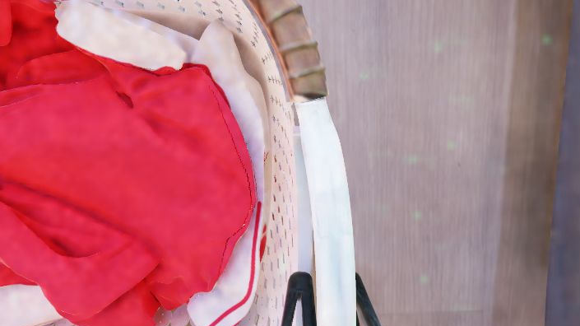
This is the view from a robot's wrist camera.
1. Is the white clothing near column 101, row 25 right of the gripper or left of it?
left
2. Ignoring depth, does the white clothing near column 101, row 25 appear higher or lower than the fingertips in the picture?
higher
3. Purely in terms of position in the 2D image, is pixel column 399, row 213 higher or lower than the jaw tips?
higher
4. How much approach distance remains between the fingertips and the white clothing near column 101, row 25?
116 millimeters
